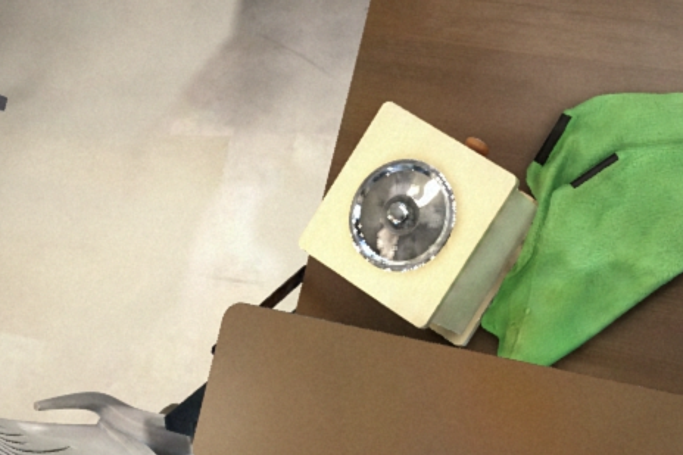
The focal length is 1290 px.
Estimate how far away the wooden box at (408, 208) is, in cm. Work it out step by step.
True span ~ 17.8 cm
Edges: (343, 167), (508, 271)
Span in pixels = sqrt((508 - 343)**2 + (271 - 167)**2) = 195 px
Distance = focal length * true span / span in pixels = 1290 * 17.8 / 195 = 117.8 cm
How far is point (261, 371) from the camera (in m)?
1.124
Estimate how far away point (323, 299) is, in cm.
125.4
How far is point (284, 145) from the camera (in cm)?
212.1
